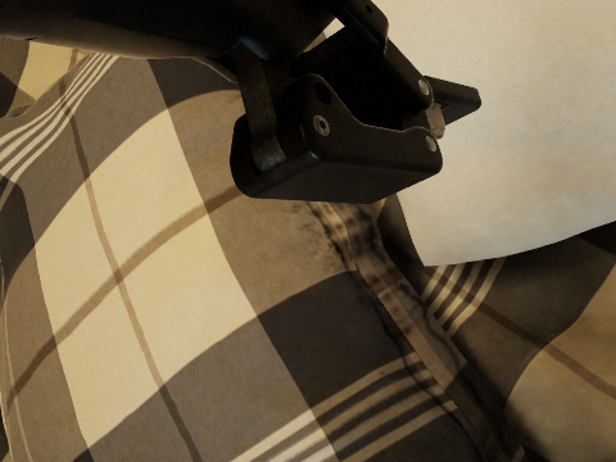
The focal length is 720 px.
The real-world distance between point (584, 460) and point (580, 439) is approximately 0.6 inches.
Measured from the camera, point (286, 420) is 15.7 inches away.
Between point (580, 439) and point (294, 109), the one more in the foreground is point (294, 109).
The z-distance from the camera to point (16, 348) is 21.1 inches.
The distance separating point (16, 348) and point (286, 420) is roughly 9.8 inches.
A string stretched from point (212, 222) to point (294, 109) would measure 10.9 inches.
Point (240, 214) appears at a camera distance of 17.2 inches.
